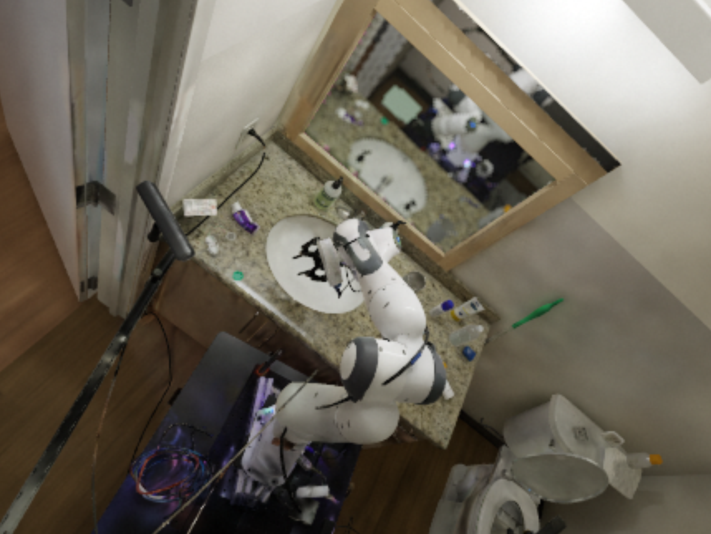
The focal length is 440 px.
<question>Need to know if the spot at pixel column 549, row 78 is further from the camera than the spot at pixel column 161, row 214. Return a boolean.</question>
<answer>true</answer>
<question>I wonder if the spot at pixel column 440, row 428 is further away from the camera than the spot at pixel column 2, row 307. Return a boolean.</question>
<answer>false</answer>
<question>camera to the spot at pixel column 481, row 234 distance pls
(in feet) Just the number.</question>
<answer>5.0</answer>
<question>What's the camera's distance to the spot at pixel column 572, row 297, in feet? Just the number.</question>
<answer>5.0</answer>
<question>I want to know how far the spot at pixel column 183, row 105 is from the camera. (in feet) Just the number.</question>
<answer>3.0</answer>
<question>Judging from the image, how far is the spot at pixel column 481, row 234 from the spot at pixel column 2, row 307, in feet? Just the number.</question>
<answer>6.2</answer>
